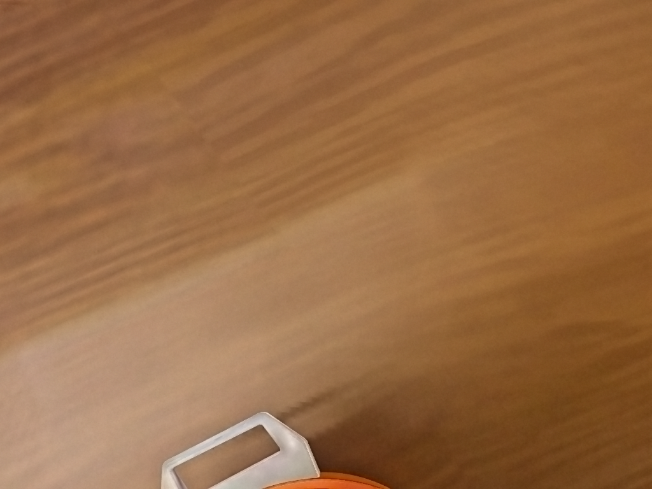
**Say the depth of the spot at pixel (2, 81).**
0.215 m.

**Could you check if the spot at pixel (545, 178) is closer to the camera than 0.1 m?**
No.

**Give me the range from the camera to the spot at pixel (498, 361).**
0.193 m.

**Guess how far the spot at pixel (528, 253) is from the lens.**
0.200 m.

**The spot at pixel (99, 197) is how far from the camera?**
0.206 m.

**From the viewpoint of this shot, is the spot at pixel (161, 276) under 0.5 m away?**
Yes.

